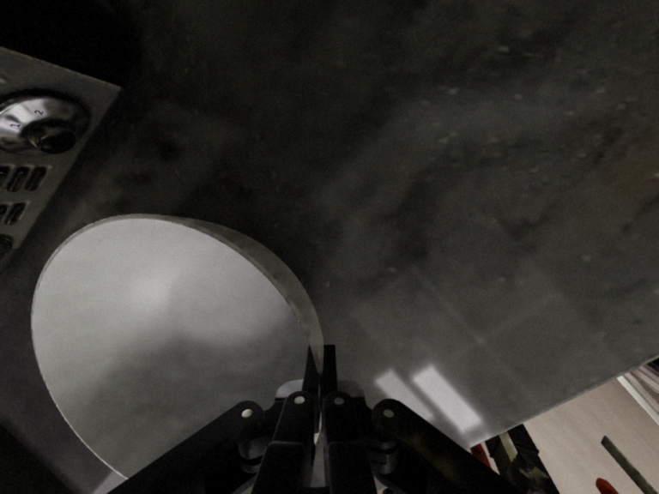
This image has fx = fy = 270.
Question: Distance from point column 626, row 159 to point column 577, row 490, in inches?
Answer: That's roughly 68.4 inches.

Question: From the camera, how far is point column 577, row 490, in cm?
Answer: Somewhere near 116.4 centimeters.

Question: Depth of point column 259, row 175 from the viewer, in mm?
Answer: That's 198 millimeters.

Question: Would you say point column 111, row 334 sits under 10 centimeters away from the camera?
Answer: no

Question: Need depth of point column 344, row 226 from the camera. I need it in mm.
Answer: Depth: 196 millimeters.

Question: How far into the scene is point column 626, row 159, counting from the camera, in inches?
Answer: Looks like 6.1 inches.

